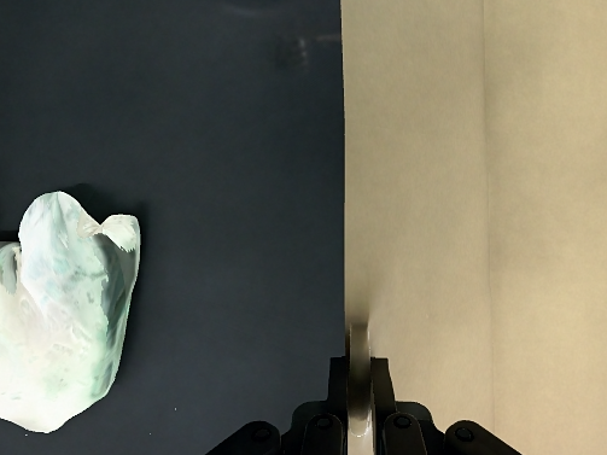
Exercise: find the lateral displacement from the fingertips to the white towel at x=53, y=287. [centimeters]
21.8 centimetres to the left
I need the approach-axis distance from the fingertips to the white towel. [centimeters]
~9.9 centimetres
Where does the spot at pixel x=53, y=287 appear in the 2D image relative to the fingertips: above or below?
above
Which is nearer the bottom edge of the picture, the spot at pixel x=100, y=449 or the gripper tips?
the spot at pixel x=100, y=449
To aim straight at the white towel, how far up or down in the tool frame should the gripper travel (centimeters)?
0.9 centimetres up
